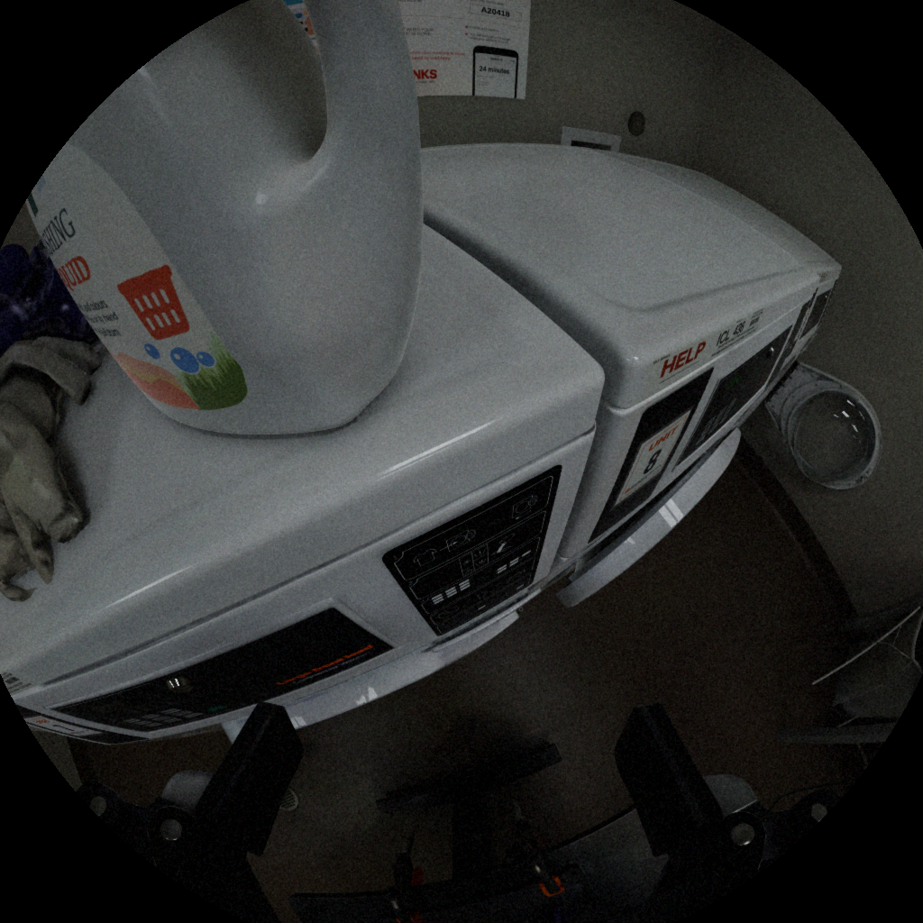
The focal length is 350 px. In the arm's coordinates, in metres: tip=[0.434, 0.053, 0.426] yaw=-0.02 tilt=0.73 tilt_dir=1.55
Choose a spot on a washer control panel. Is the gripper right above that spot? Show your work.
Washer control panel: pixel (315, 655)
Where the gripper would land: (458, 659)
Error right in the image ≈ -0.103 m
Error up in the image ≈ 0.004 m
Image right, in the arm's axes = (cos(yaw), sin(yaw)) = (cos(-0.02), sin(-0.02)) = (1.000, -0.020)
Image up, in the arm's axes = (-sin(yaw), cos(yaw)) = (0.020, 1.000)
Move = error right × image right + error up × image up = -0.103 × (1.000, -0.020) + 0.004 × (0.020, 1.000) = (-0.103, 0.006) m
New position = tip + move = (0.434, 0.053) + (-0.103, 0.006) = (0.331, 0.059) m
Length of the move = √((-0.103)² + 0.006²) = 0.103 m
Lined up (within 0.02 m)? 0.103 ≥ 0.02, so no
